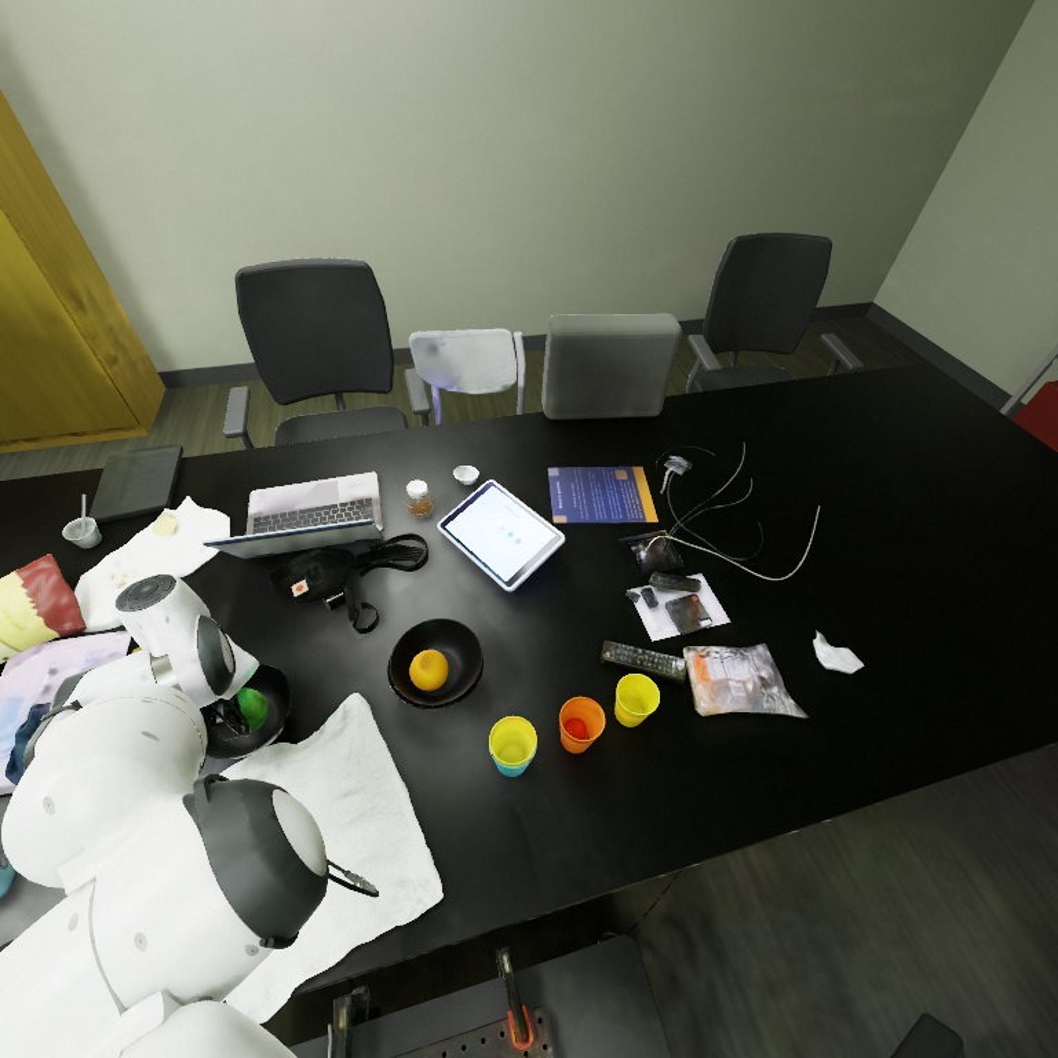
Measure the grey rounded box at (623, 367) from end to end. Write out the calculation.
Real size ≈ 37.3 cm
Edges: (544, 367), (673, 367)
Size in pixels = 673 - 544 = 129 px
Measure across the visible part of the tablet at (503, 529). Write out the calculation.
Real size ≈ 18.3 cm
Edges: (474, 561), (525, 505)
Size in pixels = √((525 - 474)² + (561 - 505)²) = 76 px
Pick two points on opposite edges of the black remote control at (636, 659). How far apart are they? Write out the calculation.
Real size ≈ 16.8 cm
Edges: (602, 651), (685, 672)
Size in pixels = √((685 - 602)² + (672 - 651)²) = 86 px
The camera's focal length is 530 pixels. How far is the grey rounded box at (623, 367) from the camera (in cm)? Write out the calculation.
Depth = focal length × real size / size in pixels = 530 × 37.3 / 129 = 153.2 cm
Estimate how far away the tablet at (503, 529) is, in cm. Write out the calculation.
Depth = focal length × real size / size in pixels = 530 × 18.3 / 76 = 127.6 cm
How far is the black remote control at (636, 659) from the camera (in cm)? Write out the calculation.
Depth = focal length × real size / size in pixels = 530 × 16.8 / 86 = 103.5 cm
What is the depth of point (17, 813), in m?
0.33
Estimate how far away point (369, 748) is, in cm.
94.7
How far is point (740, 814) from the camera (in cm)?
90.4
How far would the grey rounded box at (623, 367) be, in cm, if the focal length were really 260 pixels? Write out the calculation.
Depth = focal length × real size / size in pixels = 260 × 37.3 / 129 = 75.2 cm
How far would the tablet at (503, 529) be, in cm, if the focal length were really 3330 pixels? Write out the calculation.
Depth = focal length × real size / size in pixels = 3330 × 18.3 / 76 = 801.8 cm
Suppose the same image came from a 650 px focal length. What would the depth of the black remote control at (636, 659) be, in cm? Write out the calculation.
Depth = focal length × real size / size in pixels = 650 × 16.8 / 86 = 127.0 cm
